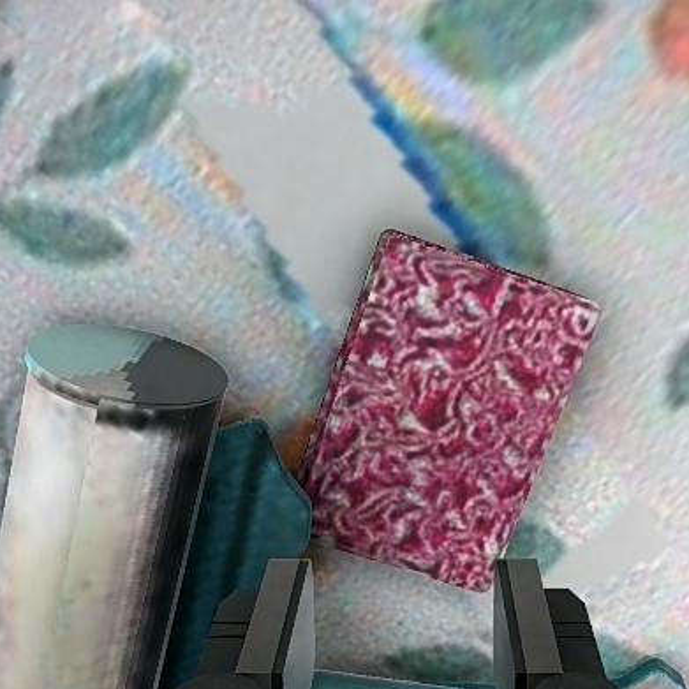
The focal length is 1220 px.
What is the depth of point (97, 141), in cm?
30.5
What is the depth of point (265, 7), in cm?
29.4
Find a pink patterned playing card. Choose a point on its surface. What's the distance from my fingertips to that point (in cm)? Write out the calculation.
Where the fingertips would meet: at (402, 627), depth ≈ 20.1 cm
Pink patterned playing card: at (437, 492), depth ≈ 32.5 cm
Forward = object depth − fingertip depth = 32.5 − 20.1 = 12.4 cm
Right of the fingertips ≈ 0.7 cm
Down from the fingertips ≈ -1.1 cm
Distance = √(forward² + right² + down²) = √(12.4² + 0.7² + (-1.1)²) = 12.5 cm
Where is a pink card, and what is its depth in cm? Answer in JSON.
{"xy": [314, 443], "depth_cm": 32.4}
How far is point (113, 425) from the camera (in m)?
0.275
